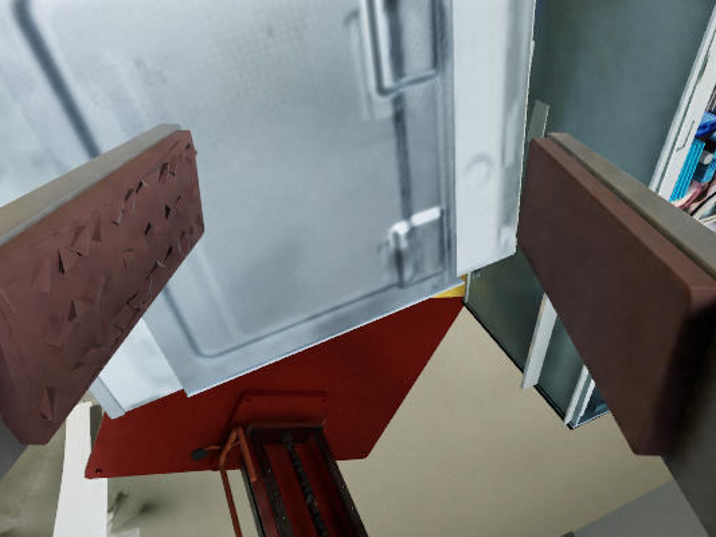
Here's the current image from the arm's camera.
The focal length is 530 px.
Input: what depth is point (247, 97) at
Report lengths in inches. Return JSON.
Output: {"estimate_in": 5.6}
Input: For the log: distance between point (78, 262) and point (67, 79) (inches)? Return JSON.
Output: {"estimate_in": 3.3}
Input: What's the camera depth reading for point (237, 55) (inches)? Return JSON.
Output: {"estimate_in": 5.3}
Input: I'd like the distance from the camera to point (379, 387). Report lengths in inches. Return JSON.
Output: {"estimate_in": 41.4}
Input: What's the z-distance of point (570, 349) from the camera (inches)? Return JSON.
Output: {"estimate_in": 8.6}
